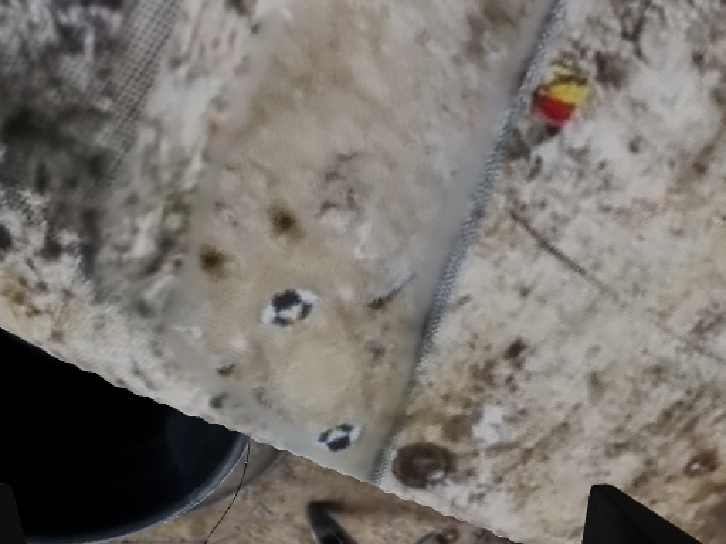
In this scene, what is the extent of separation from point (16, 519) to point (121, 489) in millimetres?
438

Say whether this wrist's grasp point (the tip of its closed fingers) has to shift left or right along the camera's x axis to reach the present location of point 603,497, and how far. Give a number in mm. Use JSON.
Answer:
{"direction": "right", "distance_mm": 44}

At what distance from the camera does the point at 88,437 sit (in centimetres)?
55.1

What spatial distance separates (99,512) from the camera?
496 millimetres

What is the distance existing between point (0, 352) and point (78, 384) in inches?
2.65

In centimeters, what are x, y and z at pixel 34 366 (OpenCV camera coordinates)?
(-27.9, 8.0, 58.9)

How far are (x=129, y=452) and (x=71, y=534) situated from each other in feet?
0.235

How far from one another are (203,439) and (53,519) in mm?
118

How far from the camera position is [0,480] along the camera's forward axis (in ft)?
1.653

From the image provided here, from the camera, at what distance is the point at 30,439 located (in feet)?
1.764

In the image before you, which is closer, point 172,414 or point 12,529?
point 12,529

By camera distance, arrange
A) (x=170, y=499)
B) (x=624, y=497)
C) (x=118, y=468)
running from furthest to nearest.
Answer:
(x=118, y=468) → (x=170, y=499) → (x=624, y=497)

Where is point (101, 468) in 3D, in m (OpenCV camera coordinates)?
(-0.199, 0.149, 0.527)

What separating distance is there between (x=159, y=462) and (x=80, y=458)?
0.069m

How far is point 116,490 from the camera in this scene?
1.667 feet

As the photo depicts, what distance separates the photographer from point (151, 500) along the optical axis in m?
0.491

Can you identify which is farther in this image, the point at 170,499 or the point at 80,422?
the point at 80,422

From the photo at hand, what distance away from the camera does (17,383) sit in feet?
1.867

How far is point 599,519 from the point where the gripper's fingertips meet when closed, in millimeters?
44

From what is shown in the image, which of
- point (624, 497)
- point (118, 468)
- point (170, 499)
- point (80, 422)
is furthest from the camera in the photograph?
point (80, 422)

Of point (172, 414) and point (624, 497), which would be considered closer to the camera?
point (624, 497)

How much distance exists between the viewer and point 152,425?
549 millimetres

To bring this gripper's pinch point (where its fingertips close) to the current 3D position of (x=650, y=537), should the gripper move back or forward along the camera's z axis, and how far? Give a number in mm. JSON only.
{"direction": "back", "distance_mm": 24}

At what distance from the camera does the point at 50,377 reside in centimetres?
58.9

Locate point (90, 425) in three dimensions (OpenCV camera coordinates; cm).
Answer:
(-22.0, 12.4, 56.0)

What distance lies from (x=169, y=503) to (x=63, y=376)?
0.182 m

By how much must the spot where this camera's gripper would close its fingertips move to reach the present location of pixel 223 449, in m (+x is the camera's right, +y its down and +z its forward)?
(-0.085, 0.082, 0.361)
